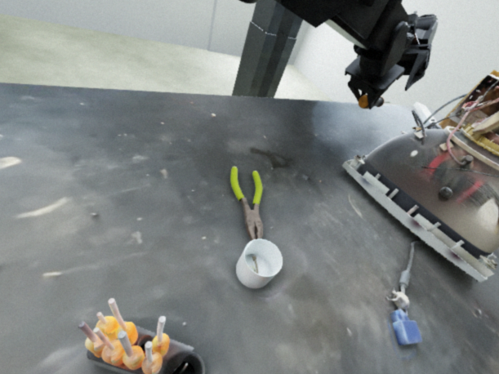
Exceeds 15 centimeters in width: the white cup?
no
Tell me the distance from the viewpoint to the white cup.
27.5 centimeters
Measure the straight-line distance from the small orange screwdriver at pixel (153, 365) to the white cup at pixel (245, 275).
13.5 centimeters
